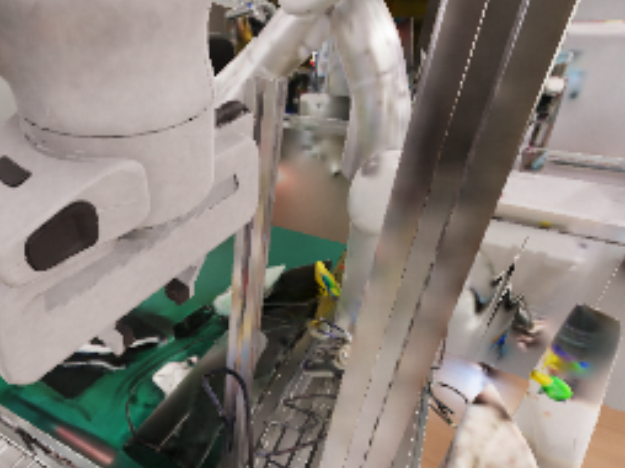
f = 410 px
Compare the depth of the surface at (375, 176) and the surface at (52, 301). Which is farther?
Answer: The surface at (375, 176).
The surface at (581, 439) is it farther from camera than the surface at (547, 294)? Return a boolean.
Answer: False
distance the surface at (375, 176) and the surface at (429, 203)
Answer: Roughly 0.610 m.
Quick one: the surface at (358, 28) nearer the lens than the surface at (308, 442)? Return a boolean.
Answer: False
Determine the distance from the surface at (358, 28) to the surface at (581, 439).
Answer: Roughly 1.057 m.
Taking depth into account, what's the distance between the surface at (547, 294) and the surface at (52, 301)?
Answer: Roughly 2.029 m.
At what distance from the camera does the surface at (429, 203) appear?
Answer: Roughly 0.154 m.
